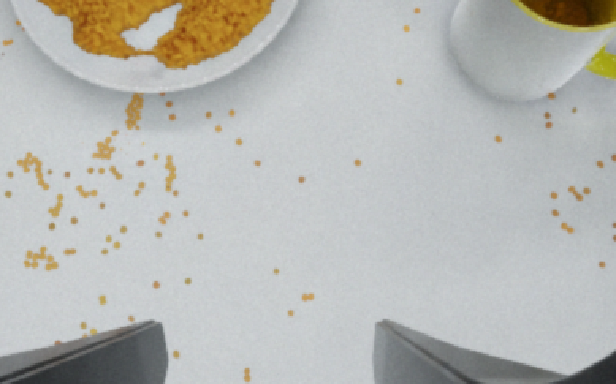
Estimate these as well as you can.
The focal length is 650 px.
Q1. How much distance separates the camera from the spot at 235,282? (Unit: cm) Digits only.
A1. 38

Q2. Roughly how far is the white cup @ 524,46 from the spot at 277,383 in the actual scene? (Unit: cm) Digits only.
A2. 22

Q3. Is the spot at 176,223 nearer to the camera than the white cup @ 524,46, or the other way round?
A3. white cup @ 524,46

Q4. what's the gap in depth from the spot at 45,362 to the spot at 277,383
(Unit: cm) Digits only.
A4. 29

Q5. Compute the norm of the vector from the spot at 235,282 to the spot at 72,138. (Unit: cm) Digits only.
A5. 13

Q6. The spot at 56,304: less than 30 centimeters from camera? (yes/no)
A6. no

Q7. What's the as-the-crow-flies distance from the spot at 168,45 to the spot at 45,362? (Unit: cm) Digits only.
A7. 34

